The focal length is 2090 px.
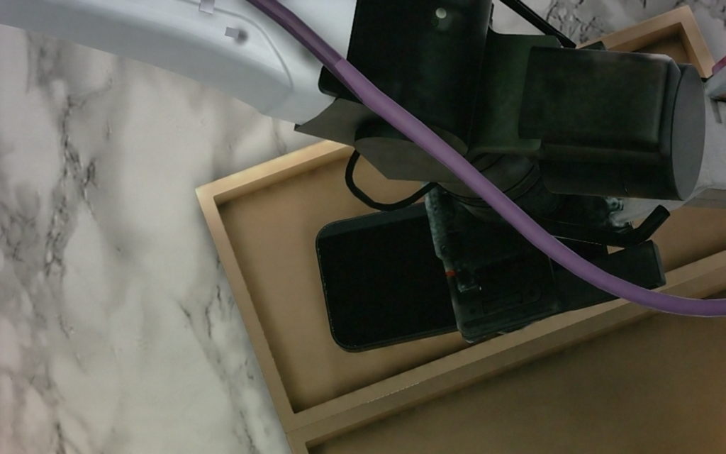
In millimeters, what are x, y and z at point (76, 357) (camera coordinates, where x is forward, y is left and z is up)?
(1154, 158, -72)

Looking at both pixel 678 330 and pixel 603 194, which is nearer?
pixel 603 194

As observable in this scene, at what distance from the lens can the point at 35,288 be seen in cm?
116.6

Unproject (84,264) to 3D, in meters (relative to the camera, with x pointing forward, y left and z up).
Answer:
(1.168, 0.155, -0.021)

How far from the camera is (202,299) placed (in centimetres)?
116.0

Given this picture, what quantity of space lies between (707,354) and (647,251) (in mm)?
178

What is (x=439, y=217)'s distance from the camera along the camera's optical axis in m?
1.000

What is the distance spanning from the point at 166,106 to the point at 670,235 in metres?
0.292

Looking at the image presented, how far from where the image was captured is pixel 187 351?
115.2 centimetres

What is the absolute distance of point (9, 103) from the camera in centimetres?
119.5

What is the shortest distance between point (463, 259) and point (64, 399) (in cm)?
27.9

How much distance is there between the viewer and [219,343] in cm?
115.3

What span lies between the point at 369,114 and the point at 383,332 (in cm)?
27.3

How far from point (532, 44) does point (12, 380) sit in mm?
422

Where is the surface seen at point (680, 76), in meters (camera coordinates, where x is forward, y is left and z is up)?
(0.857, -0.130, 0.062)

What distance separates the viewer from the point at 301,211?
3.817ft

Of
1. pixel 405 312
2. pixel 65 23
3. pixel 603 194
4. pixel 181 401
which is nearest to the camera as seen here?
pixel 65 23

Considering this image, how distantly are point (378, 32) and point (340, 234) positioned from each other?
29.2 centimetres

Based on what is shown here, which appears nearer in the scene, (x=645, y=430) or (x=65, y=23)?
(x=65, y=23)

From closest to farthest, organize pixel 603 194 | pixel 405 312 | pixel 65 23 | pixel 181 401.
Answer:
pixel 65 23 → pixel 603 194 → pixel 405 312 → pixel 181 401

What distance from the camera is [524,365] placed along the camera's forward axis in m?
1.135

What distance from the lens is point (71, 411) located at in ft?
3.761
